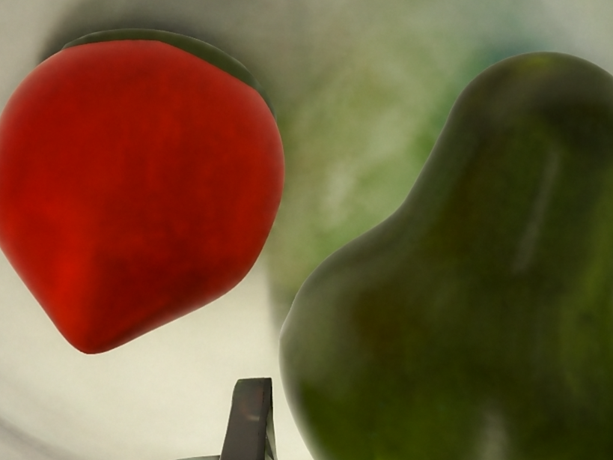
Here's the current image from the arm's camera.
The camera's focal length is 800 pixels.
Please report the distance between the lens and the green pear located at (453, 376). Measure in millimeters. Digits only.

130

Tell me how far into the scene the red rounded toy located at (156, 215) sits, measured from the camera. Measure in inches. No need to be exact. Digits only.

4

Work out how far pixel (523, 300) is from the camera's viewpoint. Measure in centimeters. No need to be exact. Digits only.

13

